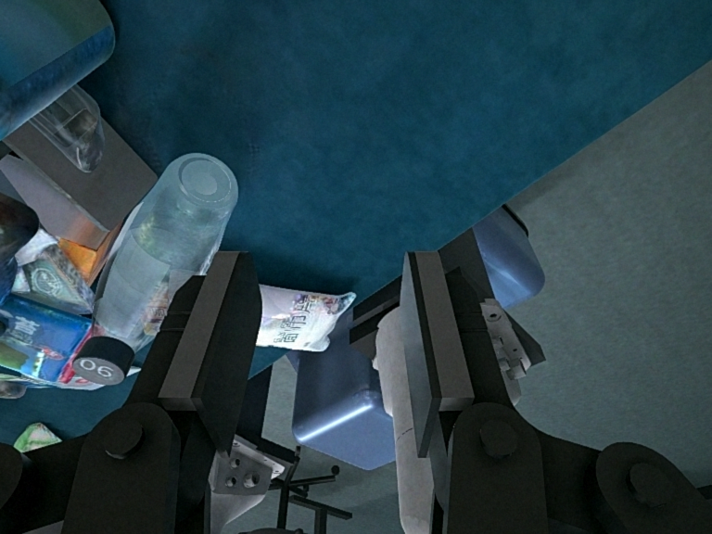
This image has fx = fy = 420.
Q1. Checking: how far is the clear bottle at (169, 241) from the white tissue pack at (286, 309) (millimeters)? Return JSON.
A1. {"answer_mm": 185}

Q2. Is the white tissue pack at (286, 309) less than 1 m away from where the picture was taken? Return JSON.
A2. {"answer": true}

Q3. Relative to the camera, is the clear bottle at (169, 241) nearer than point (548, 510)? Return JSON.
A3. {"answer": false}

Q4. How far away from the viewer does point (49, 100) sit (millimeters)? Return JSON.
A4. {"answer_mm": 251}

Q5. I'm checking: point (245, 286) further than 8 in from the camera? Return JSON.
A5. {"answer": false}

